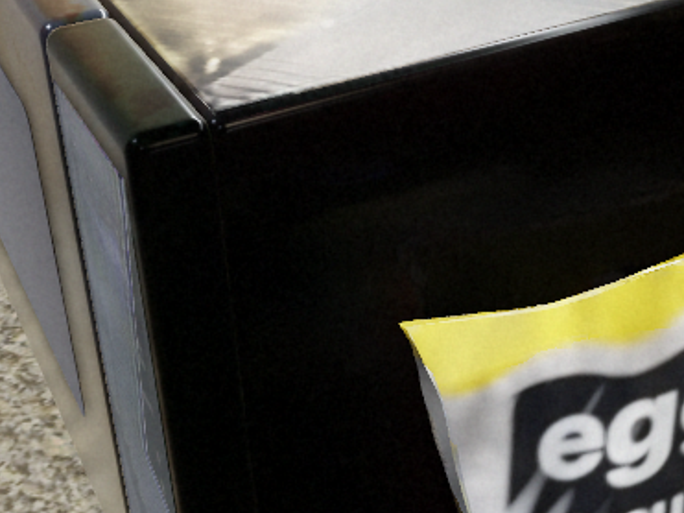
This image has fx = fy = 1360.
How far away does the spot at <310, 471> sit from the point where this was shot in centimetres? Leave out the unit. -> 57.0
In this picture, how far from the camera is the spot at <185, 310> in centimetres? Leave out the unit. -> 51.1
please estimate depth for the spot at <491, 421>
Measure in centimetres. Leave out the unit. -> 49.8
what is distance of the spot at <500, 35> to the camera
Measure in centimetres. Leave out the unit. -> 52.7
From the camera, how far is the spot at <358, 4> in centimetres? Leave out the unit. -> 57.1
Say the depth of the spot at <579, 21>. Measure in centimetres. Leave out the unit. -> 53.4
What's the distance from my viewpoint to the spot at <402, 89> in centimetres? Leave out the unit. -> 50.8
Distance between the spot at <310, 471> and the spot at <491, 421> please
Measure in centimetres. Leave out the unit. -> 10.3
